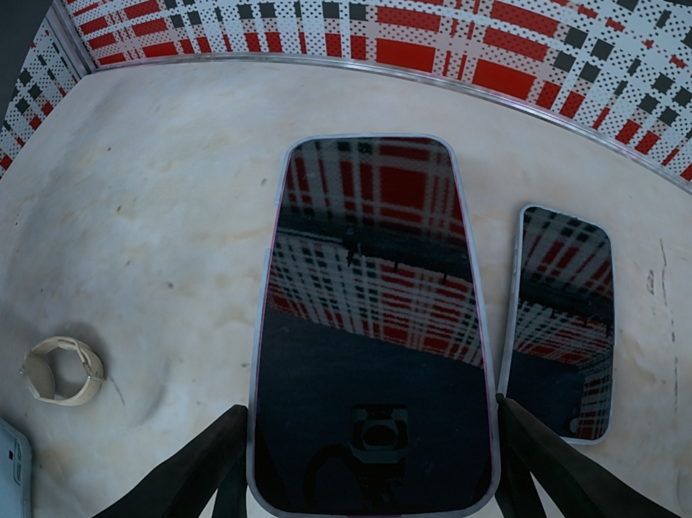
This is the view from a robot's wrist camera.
(1) How far off is the black phone near column 398, row 367 from whoever took this picture? I need it in millimeters. Number only.
Solution: 101
(2) pointing line of jaws within 40 millimeters of the black phone near column 398, row 367
Solution: Yes
(3) Relative to the gripper, how far over to the left or right is the beige wristwatch? I need it in millimeters. Number only. Positive means right.
Solution: -226
(4) how far forward along the gripper's pointing direction is the beige wristwatch relative to the finger tips
I need it in millimeters. Number only.
Solution: 40
